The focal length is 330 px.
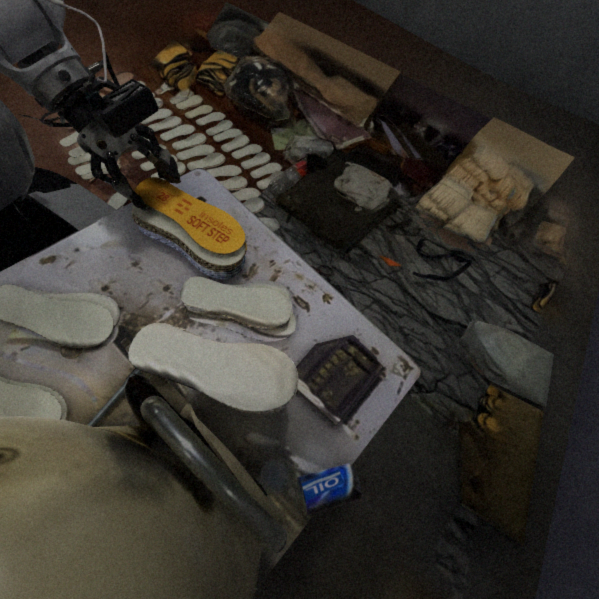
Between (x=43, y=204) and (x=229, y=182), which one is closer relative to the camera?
(x=43, y=204)

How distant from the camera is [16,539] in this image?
0.436 feet

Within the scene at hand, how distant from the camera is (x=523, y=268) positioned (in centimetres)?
171.4

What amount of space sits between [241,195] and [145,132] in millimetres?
1206

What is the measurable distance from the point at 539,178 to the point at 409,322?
104.0 centimetres

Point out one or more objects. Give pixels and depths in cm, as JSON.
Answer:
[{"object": "dark purple tray", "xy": [337, 363], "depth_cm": 52.7}, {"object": "brown paper", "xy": [351, 87], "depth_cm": 188.0}, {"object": "dark square slab", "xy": [316, 209], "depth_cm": 155.2}]

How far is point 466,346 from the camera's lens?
4.425 feet

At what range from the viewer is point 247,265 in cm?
59.1

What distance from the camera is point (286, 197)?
5.156 ft

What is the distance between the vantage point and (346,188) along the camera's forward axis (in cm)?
157.4

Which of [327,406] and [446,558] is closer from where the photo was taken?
[327,406]

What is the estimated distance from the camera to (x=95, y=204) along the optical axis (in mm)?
1102

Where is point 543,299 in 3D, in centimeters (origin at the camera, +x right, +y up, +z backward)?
(120.3, 0.0, -163.3)

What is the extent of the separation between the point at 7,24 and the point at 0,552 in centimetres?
53.3

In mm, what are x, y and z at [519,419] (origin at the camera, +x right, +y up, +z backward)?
(842, -459, -1260)

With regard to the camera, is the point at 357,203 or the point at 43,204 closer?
the point at 43,204

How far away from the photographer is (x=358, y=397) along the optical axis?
510 mm

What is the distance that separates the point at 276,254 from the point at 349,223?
101.9cm
